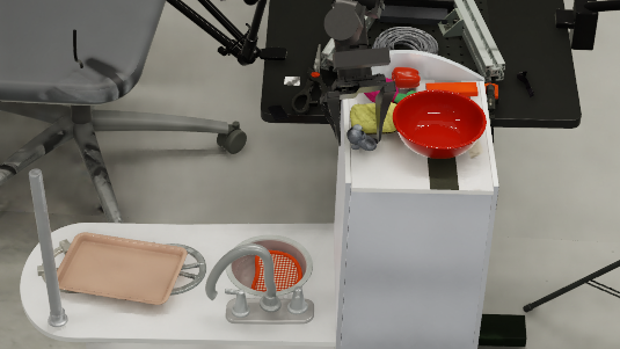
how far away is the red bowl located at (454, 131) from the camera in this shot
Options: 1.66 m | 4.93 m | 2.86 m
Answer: 2.86 m
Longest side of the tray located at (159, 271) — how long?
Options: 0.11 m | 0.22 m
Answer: 0.22 m
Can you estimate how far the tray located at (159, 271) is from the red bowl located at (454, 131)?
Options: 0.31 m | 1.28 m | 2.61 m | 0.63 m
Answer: 0.63 m
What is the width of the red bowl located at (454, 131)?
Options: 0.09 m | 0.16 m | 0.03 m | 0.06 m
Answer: 0.16 m
